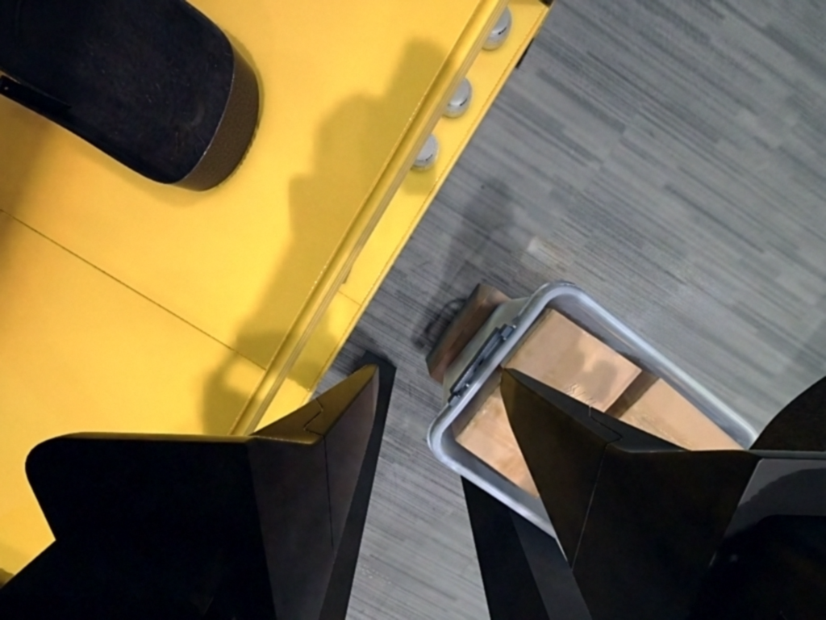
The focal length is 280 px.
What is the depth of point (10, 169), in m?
0.280
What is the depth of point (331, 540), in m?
0.065
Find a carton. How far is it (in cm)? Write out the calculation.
Pixel: (473, 312)
Endpoints: (429, 372), (496, 289)
Size in pixels = sqrt((496 - 429)^2 + (372 - 289)^2) = 107 px
Real size ≈ 35.4 cm
Depth = focal length * real size / size in pixels = 280 * 35.4 / 107 = 92.6 cm
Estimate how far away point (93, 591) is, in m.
0.031
